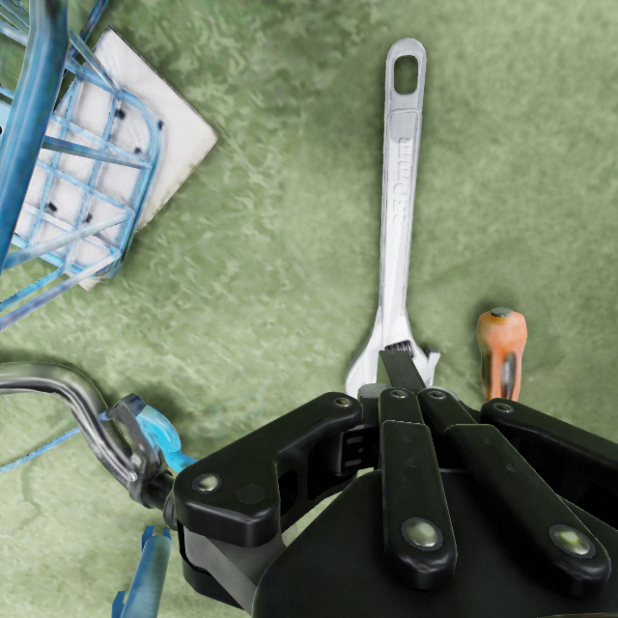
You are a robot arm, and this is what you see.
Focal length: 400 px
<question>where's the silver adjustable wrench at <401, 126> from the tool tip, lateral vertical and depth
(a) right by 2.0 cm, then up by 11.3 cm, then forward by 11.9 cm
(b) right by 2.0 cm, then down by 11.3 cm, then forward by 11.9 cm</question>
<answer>a</answer>
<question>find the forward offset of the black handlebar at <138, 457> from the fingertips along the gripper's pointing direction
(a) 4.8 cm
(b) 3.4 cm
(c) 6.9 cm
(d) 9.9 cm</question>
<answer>d</answer>
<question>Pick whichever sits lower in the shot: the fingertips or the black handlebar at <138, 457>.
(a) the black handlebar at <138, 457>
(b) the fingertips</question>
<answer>a</answer>
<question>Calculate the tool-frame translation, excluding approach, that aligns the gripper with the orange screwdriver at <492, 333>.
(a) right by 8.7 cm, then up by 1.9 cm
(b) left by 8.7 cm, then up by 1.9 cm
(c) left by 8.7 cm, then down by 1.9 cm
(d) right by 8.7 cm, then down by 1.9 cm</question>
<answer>d</answer>
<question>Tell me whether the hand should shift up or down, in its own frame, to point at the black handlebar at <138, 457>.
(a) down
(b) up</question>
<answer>a</answer>
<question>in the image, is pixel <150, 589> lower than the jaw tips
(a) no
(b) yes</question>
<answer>b</answer>
